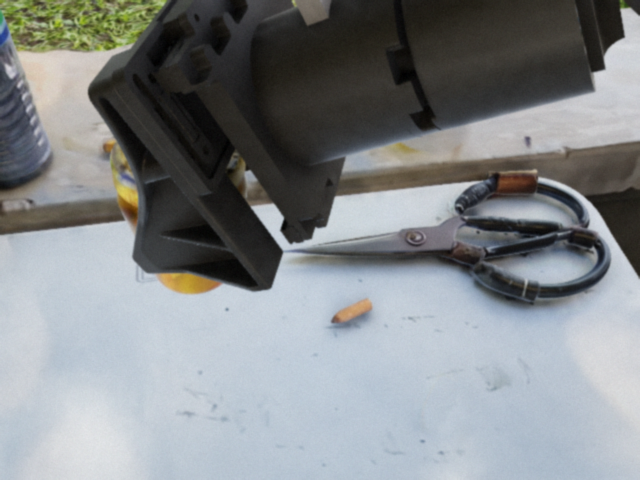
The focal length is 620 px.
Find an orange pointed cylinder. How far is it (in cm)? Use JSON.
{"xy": [354, 308], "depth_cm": 39.8}
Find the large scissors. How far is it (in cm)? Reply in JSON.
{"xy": [361, 246], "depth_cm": 43.0}
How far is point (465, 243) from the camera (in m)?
0.428
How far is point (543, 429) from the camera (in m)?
0.357
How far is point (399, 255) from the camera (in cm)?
42.9
